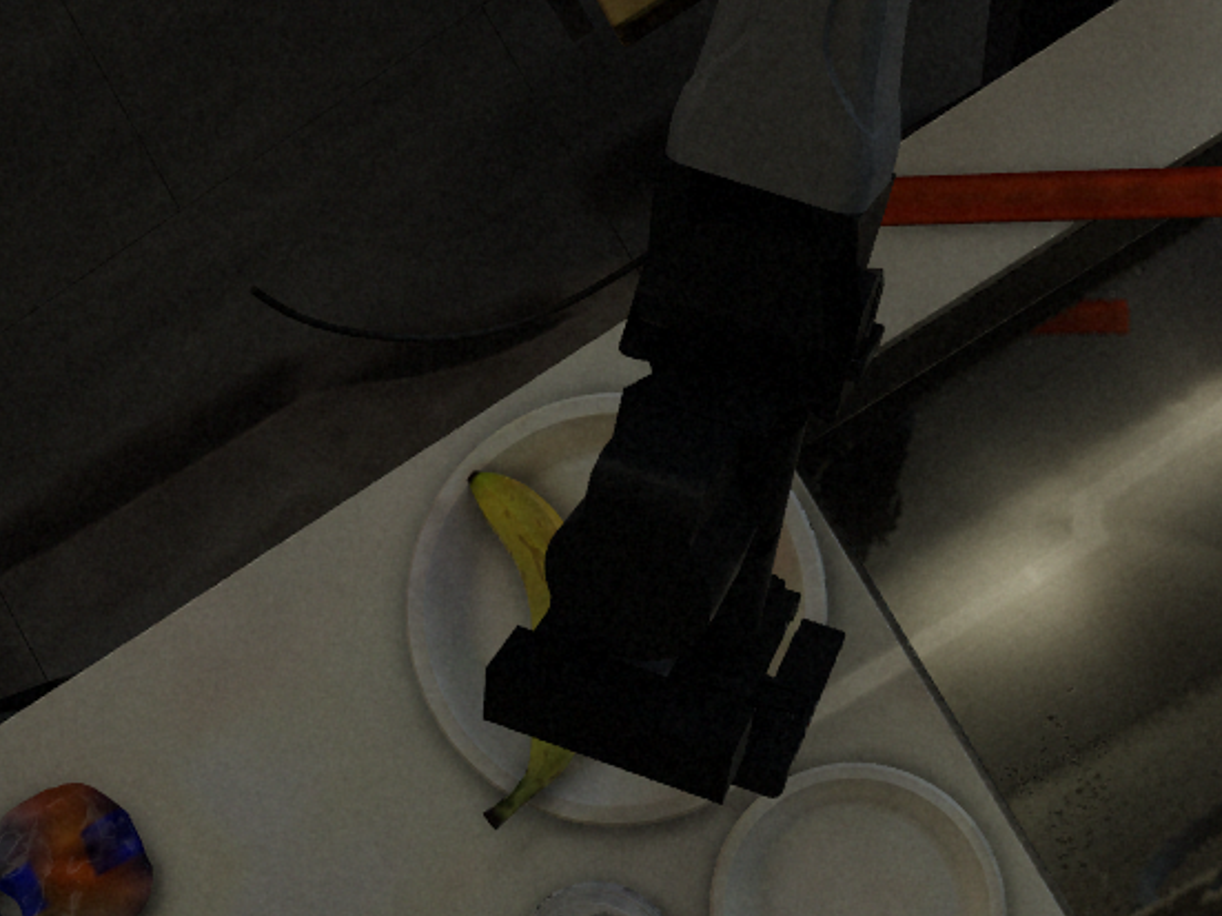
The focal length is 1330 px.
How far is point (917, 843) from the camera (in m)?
0.697
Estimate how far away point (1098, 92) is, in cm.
68.9
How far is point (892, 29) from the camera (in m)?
0.394
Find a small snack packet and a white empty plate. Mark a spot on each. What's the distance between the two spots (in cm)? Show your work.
Small snack packet: pixel (65, 892), depth ≈ 75.2 cm
White empty plate: pixel (883, 868), depth ≈ 69.9 cm
Gap across the image ≈ 45.8 cm
Depth gap = 75.2 − 69.9 = 5.3 cm
Distance = √(gap across the image² + depth gap²) = √(45.8² + 5.3²) = 46.1 cm
